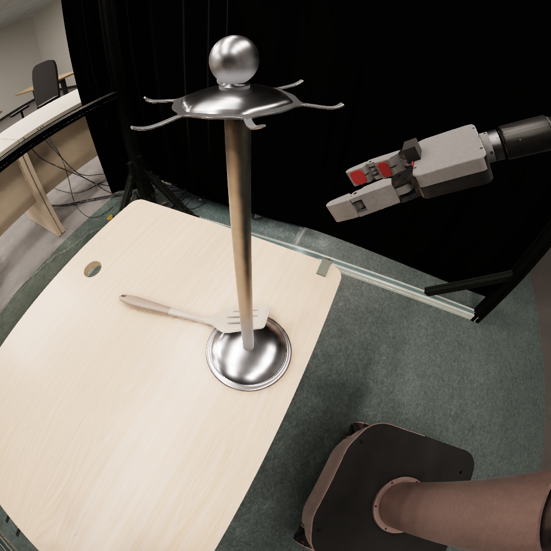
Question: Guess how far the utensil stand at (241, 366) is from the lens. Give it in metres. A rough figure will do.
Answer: 0.43 m.

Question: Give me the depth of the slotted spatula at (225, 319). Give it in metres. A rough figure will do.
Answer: 0.48 m.

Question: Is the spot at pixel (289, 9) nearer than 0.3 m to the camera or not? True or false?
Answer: False.

